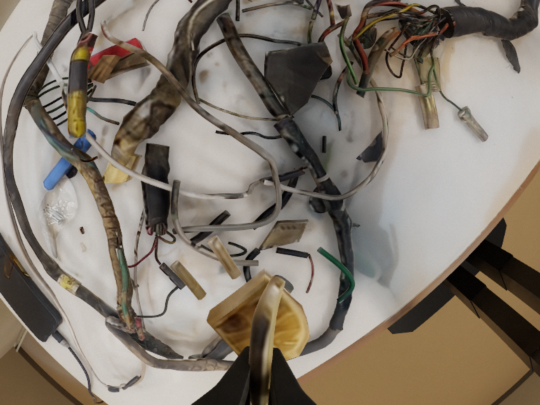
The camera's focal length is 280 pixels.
Measure how much further back the black charging cable at (58, 335) is relative to the wiring harness branch at (126, 295). I need it in centimetres.
I'd say 5 cm.

Checking: how far is the yellow connector at (250, 313) from the spot at pixel (346, 298)? I need it in centimetres.
Best guess: 14 cm.

What is the direct line distance between the black smartphone at (39, 311) and the wiring harness branch at (126, 295)? I need it in centimetres.
Estimated: 17 cm.

If you stretched a string from the spot at pixel (387, 390) straight to the spot at pixel (129, 346), how long would it be? I need it in centimetres.
Straight line: 166 cm.

depth from camera for the yellow connector at (250, 313)
I need it in centimetres.
Roughly 10 cm from the viewpoint.

Tell me how far into the scene the spot at pixel (518, 13) sits, measured from the camera. I need it in centimetres.
Looks like 15 cm.

Roughly how far is the black charging cable at (58, 335) from the spot at pixel (109, 328) in the actual scene? I need it in centimetres.
I'd say 13 cm.

